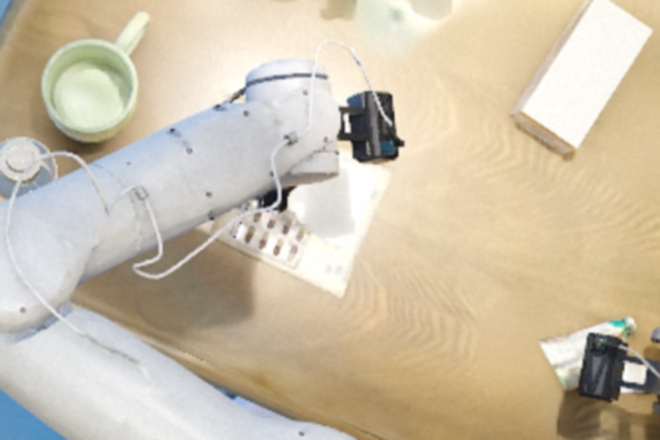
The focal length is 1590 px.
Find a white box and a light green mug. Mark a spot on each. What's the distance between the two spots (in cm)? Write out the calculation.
White box: at (571, 115), depth ~ 175.7 cm
Light green mug: at (84, 94), depth ~ 175.3 cm
Gap in the image plane ~ 53.9 cm
Depth gap = 175.7 - 175.3 = 0.4 cm
Straight-line distance = sqrt(gap in the image plane**2 + depth gap**2) = sqrt(53.9**2 + 0.4**2) = 53.9 cm
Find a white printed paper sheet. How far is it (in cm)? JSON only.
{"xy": [333, 268], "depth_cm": 176.3}
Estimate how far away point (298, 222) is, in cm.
176.2
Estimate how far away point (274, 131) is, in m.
1.299
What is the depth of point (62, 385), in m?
1.143
